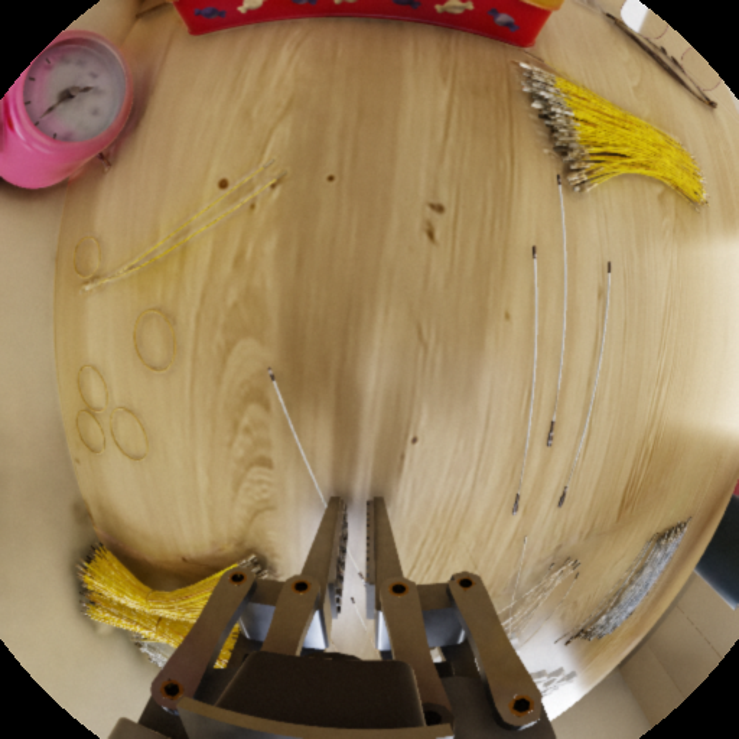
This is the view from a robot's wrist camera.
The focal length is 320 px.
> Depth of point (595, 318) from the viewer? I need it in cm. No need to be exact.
Looks like 13 cm.
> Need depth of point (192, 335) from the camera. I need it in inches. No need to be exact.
Maybe 5 in.
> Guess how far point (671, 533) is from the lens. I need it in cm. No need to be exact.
Roughly 15 cm.
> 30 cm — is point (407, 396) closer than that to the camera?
yes
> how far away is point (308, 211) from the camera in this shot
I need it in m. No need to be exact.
About 0.12 m from the camera.
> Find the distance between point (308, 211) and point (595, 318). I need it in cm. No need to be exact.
That's roughly 14 cm.
